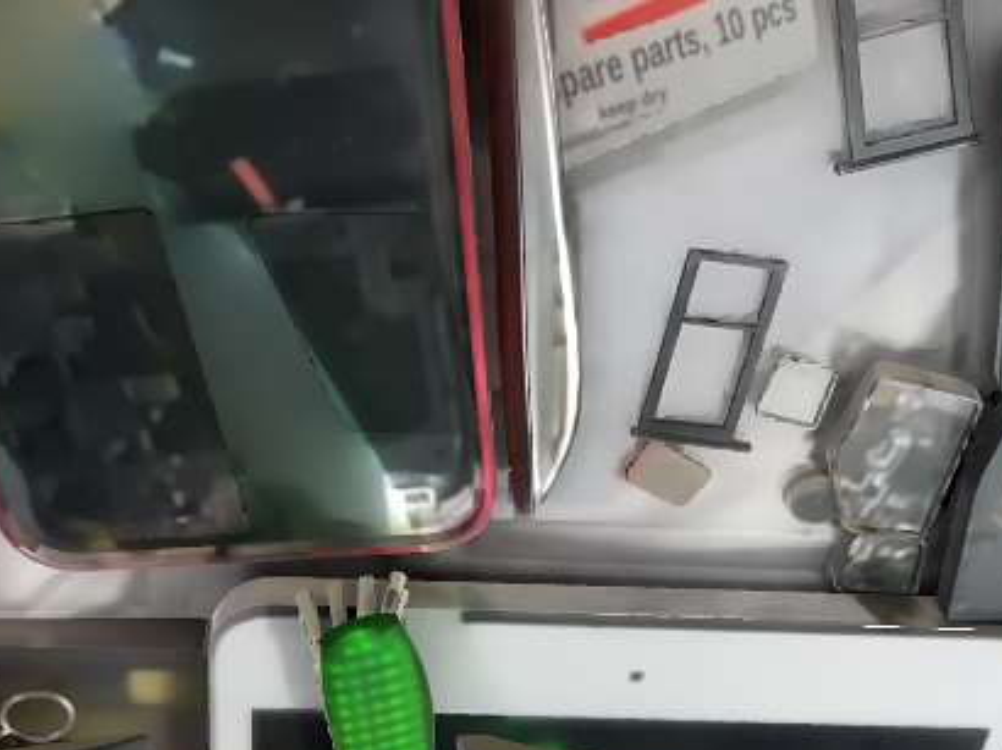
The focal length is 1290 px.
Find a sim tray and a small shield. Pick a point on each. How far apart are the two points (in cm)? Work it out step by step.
Sim tray: at (956, 57), depth ≈ 16.6 cm
Small shield: at (805, 394), depth ≈ 19.8 cm
Offset across the image ≈ 4.3 cm
Depth offset = 19.8 − 16.6 = 3.2 cm
Distance = √(offset across the image² + depth offset²) = √(4.3² + 3.2²) = 5.4 cm
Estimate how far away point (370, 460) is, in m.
0.197
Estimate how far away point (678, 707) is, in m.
0.214
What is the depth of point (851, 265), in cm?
18.6
